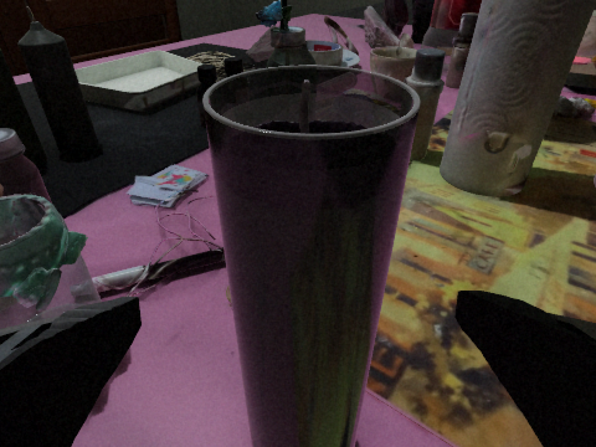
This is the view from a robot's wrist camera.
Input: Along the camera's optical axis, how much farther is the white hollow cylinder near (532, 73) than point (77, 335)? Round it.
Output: Around 8 inches
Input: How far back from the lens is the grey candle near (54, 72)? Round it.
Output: Around 13 inches
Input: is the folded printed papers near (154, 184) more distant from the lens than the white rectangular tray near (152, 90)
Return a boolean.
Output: False
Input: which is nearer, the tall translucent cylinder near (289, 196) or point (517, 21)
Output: The tall translucent cylinder near (289, 196)
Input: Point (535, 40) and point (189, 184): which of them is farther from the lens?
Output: Point (189, 184)
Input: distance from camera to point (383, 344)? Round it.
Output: Around 8 inches
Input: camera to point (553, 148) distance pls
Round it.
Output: Around 16 inches
